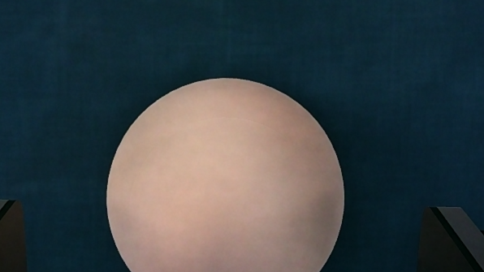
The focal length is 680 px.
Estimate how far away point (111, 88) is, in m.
0.20
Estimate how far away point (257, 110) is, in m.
0.16
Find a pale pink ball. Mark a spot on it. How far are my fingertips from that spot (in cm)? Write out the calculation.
Where the fingertips would meet: pixel (223, 232), depth ≈ 15.3 cm
Pale pink ball: pixel (209, 237), depth ≈ 14.8 cm
Forward = object depth − fingertip depth = 14.8 − 15.3 = -0.5 cm
Right of the fingertips ≈ -0.3 cm
Down from the fingertips ≈ 0.0 cm
Distance = √(forward² + right² + down²) = √((-0.5)² + (-0.3)² + 0.0²) = 0.6 cm
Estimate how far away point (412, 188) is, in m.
0.21
